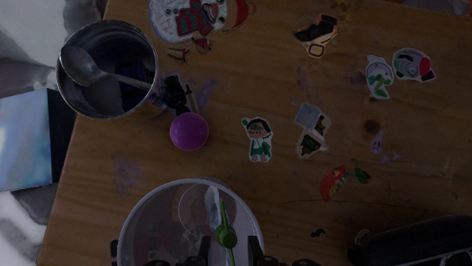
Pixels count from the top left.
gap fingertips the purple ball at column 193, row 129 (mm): 150
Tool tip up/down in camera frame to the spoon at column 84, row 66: up
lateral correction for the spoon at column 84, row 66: left
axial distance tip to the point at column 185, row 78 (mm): 161
